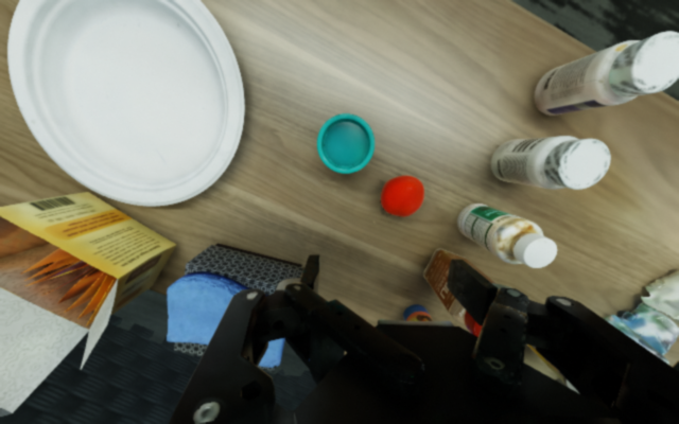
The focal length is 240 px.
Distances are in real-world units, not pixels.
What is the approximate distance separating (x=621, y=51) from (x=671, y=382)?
9.36 inches

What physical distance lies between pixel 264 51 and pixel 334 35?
0.234 feet

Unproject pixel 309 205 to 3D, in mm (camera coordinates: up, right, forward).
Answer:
(8, -35, 274)

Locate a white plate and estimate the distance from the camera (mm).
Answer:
(163, 124), 249 mm

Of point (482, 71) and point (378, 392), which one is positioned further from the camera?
point (482, 71)

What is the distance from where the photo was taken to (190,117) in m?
0.247

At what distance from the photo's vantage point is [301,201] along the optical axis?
273mm

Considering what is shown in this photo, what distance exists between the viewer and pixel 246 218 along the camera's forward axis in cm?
27.8

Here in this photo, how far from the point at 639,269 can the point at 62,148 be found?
0.680 metres

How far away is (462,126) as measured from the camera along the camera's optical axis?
255 mm

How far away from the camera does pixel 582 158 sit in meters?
0.182

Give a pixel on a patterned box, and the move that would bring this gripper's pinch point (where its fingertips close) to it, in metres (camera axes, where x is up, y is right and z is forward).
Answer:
(275, 270), offset (-0.030, -0.100, 0.091)

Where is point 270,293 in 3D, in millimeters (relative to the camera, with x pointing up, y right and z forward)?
(-81, -70, 235)

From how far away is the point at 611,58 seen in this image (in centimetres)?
18.1

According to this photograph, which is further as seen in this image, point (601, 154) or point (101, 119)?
point (101, 119)

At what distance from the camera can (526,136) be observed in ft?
0.847

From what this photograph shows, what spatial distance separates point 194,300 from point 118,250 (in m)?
0.095

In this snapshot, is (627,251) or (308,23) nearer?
(308,23)

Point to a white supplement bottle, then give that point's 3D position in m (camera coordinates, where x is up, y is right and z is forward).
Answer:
(518, 153), at (0.056, 0.171, 0.225)

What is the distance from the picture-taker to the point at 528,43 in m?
0.236
